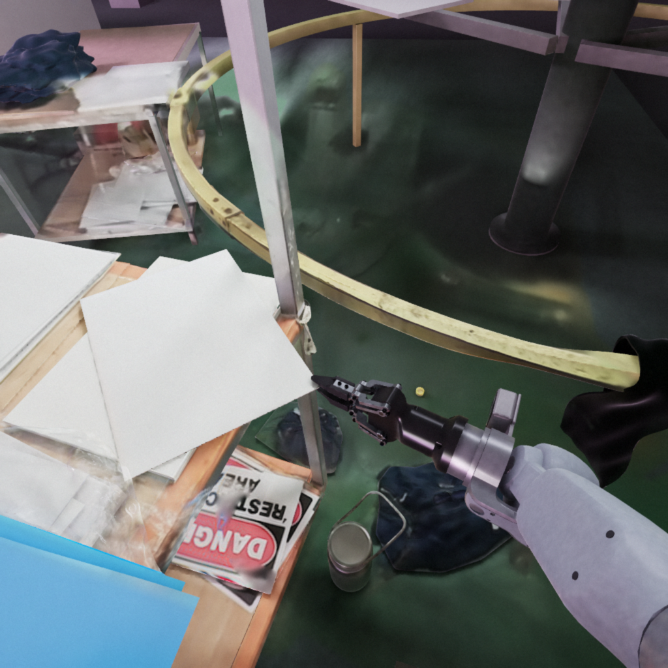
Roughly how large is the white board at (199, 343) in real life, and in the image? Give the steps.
Real span ≈ 25.1 cm
Opposite edges: (102, 390), (268, 310)
Apparent span = √((268 - 102)² + (390 - 310)²) = 184 px
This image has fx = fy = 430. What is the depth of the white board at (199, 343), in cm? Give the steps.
Depth = focal length · real span / apparent span = 430 · 25.1 / 184 = 58.7 cm
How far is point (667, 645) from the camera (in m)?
0.201
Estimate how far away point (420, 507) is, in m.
1.152
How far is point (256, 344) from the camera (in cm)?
61.6
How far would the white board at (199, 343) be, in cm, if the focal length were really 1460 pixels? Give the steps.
Depth = focal length · real span / apparent span = 1460 · 25.1 / 184 = 199.2 cm
